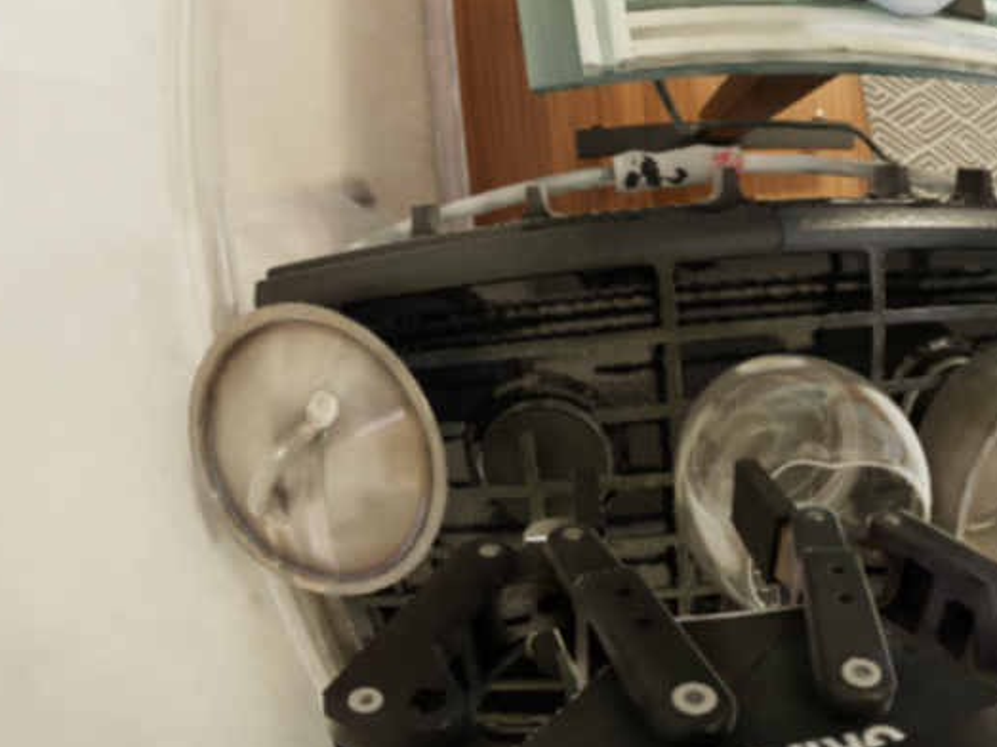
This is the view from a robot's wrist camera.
How far across, left or right, is the hanging towel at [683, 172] from the jaws? I need it in inches. No need to be exact.
Answer: Right: 3 inches
How far in front of the end effector tip, along its axis, is the metal pot lid? I need it in inches. No need to be exact.
Answer: ~5 inches
State the gripper-frame displacement from the fingertips to the point at [142, 473]. I need it in inches. No need to be exact.
Answer: Left: 14 inches, down: 3 inches, forward: 6 inches
